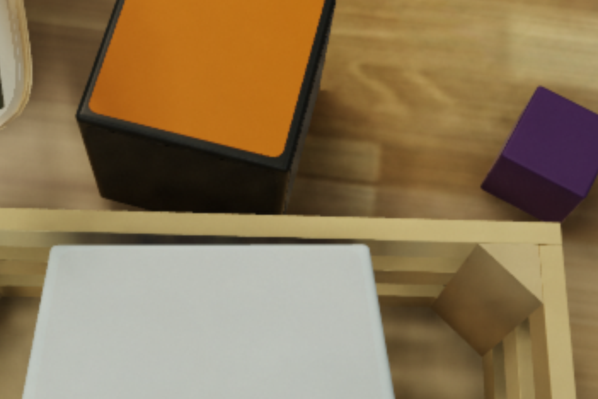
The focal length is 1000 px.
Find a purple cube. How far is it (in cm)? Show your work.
Position in the image: (529, 161)
Edges: (523, 211), (577, 104)
Span in pixels = √((577 − 523)² + (211 − 104)²) = 120 px
True span ≈ 3.4 cm
Distance = focal length × true span ÷ span in pixels = 1000 × 3.4 ÷ 120 = 28.3 cm
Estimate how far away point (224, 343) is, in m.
0.199
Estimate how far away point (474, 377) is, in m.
0.274
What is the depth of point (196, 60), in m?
0.248
